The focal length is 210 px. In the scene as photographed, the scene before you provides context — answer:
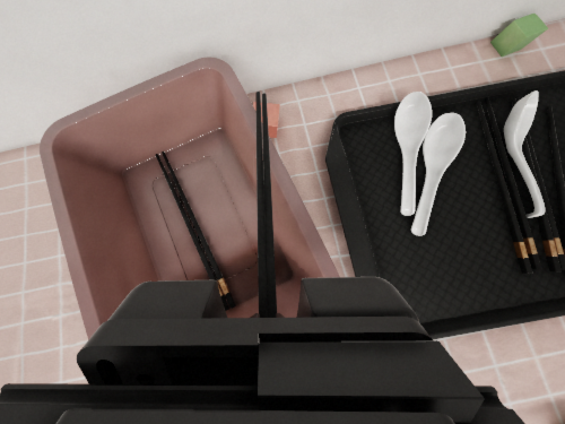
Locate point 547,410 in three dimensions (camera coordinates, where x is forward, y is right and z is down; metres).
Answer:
(0.286, 0.289, 0.222)

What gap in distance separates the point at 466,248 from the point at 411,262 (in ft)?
0.236

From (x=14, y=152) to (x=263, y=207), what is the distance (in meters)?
0.422

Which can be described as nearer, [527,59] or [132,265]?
[132,265]

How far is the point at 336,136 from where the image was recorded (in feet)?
0.958

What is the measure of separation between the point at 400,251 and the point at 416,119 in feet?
0.595

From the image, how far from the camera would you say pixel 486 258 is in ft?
0.997

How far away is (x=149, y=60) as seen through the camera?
0.706 ft

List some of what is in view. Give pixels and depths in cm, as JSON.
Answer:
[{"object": "green cube", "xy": [518, 41], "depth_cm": 33.8}, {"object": "white spoon", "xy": [450, 133], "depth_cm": 30.8}, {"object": "black tray", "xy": [461, 247], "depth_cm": 30.3}]

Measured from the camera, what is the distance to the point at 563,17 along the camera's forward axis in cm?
38.0

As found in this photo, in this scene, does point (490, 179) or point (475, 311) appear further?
point (490, 179)

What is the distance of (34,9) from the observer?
143 millimetres

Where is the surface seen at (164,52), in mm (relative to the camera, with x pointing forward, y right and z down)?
(213, -136, -178)

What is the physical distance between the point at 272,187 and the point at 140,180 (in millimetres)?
202

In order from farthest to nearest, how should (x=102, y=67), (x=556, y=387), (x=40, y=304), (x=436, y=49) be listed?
(x=436, y=49) → (x=556, y=387) → (x=40, y=304) → (x=102, y=67)

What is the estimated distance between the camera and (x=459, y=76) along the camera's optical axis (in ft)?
1.149

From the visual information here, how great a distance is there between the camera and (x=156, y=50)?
208mm

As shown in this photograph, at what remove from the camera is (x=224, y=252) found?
0.273 metres
